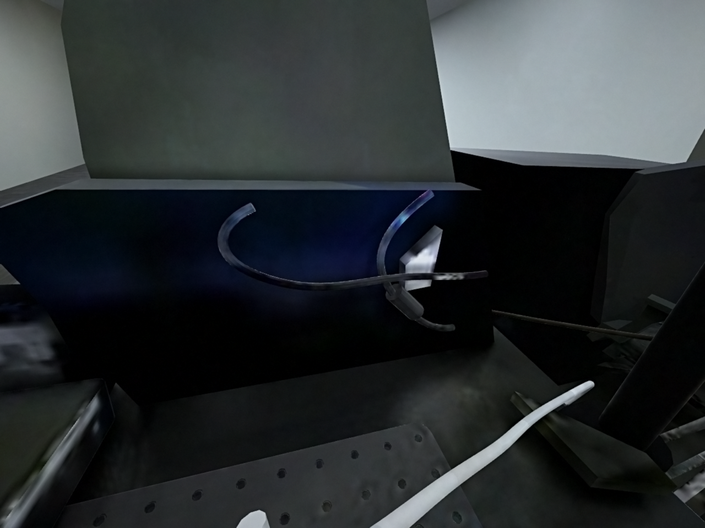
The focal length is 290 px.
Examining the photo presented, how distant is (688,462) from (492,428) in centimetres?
113.7

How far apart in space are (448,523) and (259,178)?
0.264 metres

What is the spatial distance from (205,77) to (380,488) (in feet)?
0.955

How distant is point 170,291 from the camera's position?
207mm

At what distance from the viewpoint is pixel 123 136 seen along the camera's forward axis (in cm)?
19.2

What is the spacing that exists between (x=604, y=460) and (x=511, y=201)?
898 mm

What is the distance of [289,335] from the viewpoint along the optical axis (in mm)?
254

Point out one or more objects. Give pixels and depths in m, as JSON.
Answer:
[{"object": "dark angular slab", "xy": [633, 471], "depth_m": 0.201}]

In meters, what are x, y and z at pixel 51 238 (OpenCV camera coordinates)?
(-0.177, -0.015, 0.172)

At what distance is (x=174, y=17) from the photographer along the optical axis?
0.174m

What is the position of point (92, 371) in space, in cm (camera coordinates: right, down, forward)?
(-20.3, 8.4, 22.8)

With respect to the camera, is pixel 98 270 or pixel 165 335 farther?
pixel 165 335

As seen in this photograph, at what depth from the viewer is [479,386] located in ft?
0.934

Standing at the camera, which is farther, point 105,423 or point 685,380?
point 105,423

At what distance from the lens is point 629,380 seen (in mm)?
223

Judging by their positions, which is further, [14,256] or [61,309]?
[61,309]

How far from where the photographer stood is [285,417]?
0.243 metres

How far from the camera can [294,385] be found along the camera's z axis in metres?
0.272
